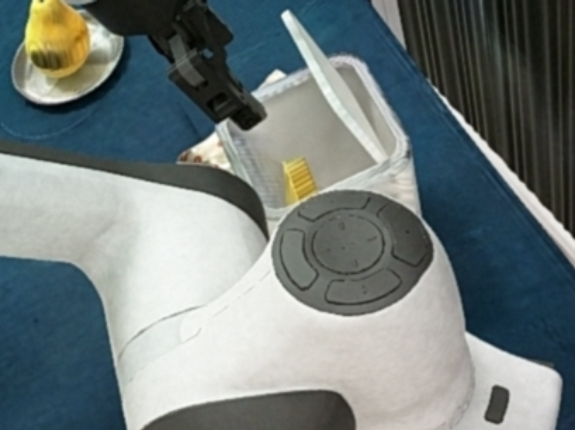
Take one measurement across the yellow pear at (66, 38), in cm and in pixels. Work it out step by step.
Physical size: about 7.2 cm
Edge pixels: (25, 38), (89, 38)
Apparent size = 89 - 25 = 64 px
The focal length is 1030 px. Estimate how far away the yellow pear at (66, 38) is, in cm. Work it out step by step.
Depth = focal length * physical size / apparent size = 1030 * 7.2 / 64 = 115.9 cm
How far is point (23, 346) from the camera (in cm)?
104.8
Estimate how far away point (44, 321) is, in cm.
105.5
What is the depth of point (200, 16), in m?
0.689
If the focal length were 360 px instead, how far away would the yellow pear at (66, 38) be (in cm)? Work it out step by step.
Depth = focal length * physical size / apparent size = 360 * 7.2 / 64 = 40.5 cm
